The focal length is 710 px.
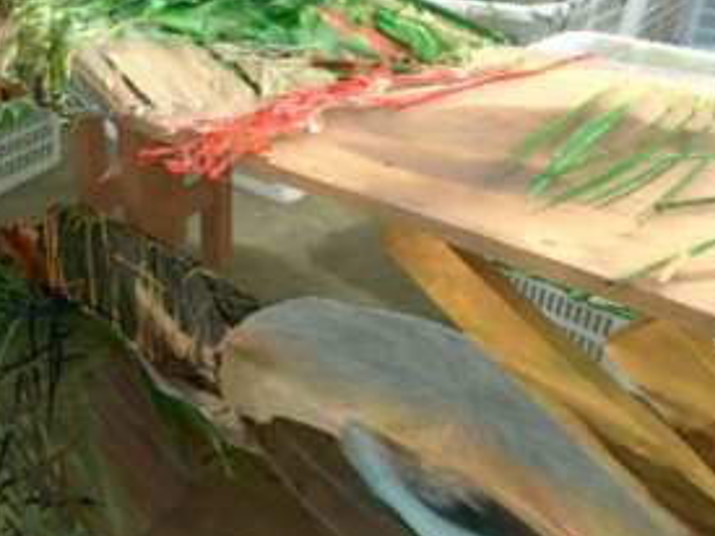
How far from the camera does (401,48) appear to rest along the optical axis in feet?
2.45

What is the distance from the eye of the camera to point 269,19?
0.68 meters

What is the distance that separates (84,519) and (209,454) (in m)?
0.20

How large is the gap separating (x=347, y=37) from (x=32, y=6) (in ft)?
1.03

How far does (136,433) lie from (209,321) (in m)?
0.23

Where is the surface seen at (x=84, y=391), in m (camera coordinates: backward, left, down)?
(-0.725, 0.293, 0.133)

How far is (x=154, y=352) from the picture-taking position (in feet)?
3.27

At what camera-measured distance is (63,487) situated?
0.67 meters

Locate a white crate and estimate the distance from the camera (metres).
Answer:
[24,152], 1.411 metres

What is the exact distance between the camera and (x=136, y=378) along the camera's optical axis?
784mm

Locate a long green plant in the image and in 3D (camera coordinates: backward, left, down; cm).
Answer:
[601,120], at (-64.4, -19.5, -12.6)

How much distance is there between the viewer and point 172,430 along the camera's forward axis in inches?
33.54

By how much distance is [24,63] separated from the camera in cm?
59.1

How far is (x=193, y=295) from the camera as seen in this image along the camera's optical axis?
962 mm

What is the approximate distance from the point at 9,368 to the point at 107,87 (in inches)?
12.45

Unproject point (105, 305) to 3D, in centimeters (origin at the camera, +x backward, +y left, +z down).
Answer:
(-98.7, 36.9, 5.7)
